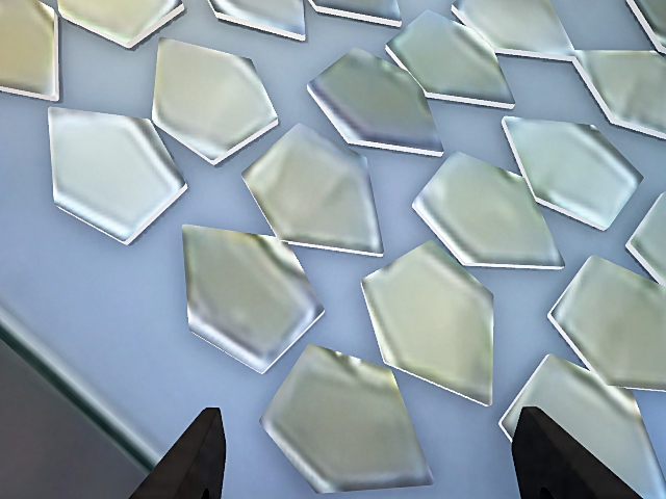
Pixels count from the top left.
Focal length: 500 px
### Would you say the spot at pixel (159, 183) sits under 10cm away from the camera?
No.

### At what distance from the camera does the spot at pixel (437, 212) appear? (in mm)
Maybe 182mm.

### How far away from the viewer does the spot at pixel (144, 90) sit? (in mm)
194mm or so.

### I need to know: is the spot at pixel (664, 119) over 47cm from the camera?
No.

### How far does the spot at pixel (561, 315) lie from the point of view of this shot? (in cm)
About 17cm from the camera.

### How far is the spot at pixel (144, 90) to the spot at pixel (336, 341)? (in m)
It's about 0.12m.

